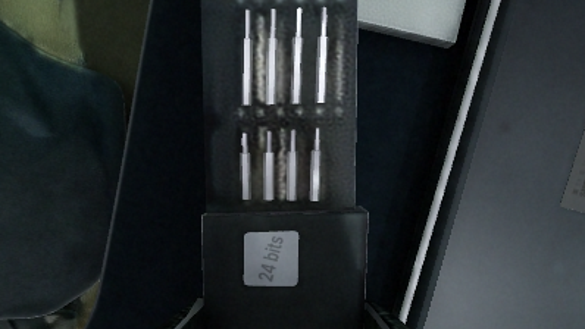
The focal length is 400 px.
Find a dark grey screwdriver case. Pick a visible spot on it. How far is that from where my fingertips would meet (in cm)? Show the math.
Where the fingertips would meet: at (283, 297), depth ~ 14.2 cm
Dark grey screwdriver case: at (306, 59), depth ~ 12.6 cm
Ahead = object depth - fingertip depth = 12.6 - 14.2 = -1.6 cm
Right of the fingertips ~ 0.7 cm
Down from the fingertips ~ -7.9 cm
Straight-line distance = sqrt(ahead**2 + right**2 + down**2) = sqrt((-1.6)**2 + 0.7**2 + (-7.9)**2) = 8.1 cm
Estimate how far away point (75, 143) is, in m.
0.33
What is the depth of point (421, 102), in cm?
19.5
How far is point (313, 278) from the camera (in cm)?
13.3
